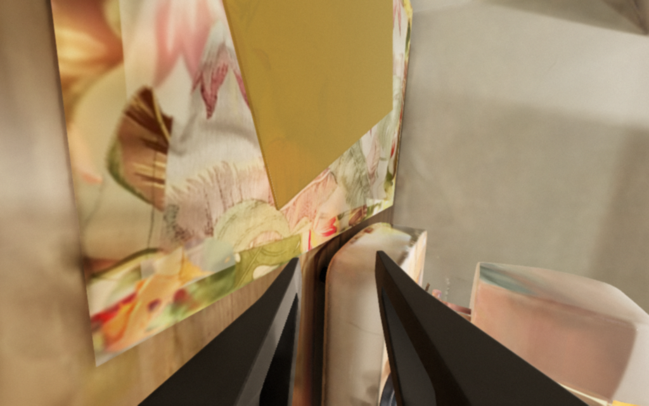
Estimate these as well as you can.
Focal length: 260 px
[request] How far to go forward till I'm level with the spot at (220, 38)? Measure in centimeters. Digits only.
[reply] 7.3
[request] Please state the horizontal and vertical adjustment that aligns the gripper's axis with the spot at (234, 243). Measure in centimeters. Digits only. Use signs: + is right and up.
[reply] (-6.2, -2.1)
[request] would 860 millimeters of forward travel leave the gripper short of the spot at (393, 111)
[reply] Nope.
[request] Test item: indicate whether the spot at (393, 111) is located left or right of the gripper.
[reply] right
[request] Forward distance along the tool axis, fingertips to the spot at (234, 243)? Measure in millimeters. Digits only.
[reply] 39
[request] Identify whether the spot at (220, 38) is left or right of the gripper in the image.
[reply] left
